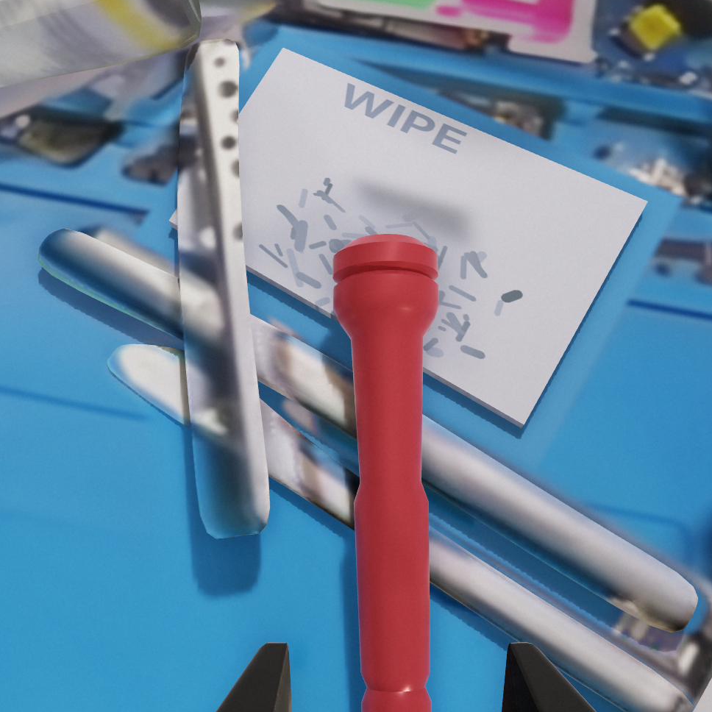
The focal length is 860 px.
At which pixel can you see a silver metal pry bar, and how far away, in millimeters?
(579, 558), 130 millimeters

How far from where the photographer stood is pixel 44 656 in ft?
0.43

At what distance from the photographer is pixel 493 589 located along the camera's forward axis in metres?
0.13

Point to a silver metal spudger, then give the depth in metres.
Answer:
(213,184), 0.150 metres

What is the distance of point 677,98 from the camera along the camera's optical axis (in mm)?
162

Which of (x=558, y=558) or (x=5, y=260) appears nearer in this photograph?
(x=558, y=558)

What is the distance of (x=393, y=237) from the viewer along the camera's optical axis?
129mm

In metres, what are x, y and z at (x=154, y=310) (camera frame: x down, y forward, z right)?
(-0.008, 0.143, -0.034)

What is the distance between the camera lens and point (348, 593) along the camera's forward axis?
0.13 metres

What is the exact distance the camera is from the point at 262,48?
166mm

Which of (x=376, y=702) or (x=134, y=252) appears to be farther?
(x=134, y=252)

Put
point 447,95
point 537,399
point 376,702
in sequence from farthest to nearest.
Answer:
point 447,95, point 537,399, point 376,702

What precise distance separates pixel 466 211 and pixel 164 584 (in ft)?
0.27

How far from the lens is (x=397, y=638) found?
11.9cm

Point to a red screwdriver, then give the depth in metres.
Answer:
(390, 593), 0.120 metres

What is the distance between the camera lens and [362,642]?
0.12 meters

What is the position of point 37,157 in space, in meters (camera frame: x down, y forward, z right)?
(-0.037, 0.159, -0.059)

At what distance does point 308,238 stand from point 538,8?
6.7cm

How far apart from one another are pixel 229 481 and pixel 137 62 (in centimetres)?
8.6

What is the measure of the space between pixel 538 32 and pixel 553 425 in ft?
0.26
